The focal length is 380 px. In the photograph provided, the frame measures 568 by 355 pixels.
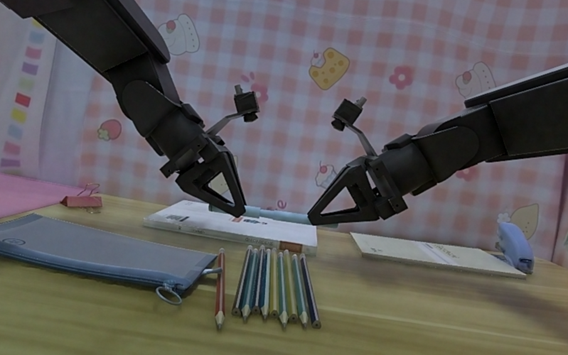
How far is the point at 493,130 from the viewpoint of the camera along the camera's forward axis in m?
0.433

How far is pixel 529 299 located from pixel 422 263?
0.122 meters

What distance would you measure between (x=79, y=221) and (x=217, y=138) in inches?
8.12

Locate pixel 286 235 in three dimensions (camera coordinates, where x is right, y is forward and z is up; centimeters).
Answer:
(0.3, 53.0, -8.1)

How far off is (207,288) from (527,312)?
31.8 cm

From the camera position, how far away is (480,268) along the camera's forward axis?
1.712ft

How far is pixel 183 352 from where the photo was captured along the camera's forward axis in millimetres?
225

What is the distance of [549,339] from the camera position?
0.334 metres

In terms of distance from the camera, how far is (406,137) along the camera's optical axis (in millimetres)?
450

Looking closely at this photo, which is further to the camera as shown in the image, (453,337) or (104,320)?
(453,337)

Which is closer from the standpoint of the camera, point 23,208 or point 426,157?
point 426,157

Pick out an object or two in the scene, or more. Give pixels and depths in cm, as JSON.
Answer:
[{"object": "light blue stapler", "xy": [510, 232], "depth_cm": 57.8}, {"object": "black striped pencil", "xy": [245, 270], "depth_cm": 37.4}, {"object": "dark blue striped pencil", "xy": [317, 325], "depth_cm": 28.7}, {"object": "cream notebook", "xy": [391, 247], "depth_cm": 58.0}, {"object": "red pencil", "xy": [221, 256], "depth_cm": 40.5}, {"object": "blue pen pouch", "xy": [72, 247], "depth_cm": 35.0}]

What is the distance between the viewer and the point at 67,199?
0.529 meters

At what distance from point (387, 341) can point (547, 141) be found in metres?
0.251

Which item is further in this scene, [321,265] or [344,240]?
[344,240]

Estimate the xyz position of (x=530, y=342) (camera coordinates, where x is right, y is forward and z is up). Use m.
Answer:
(0.201, 0.322, -0.136)

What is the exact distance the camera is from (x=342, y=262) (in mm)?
485

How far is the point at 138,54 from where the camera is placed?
1.405ft
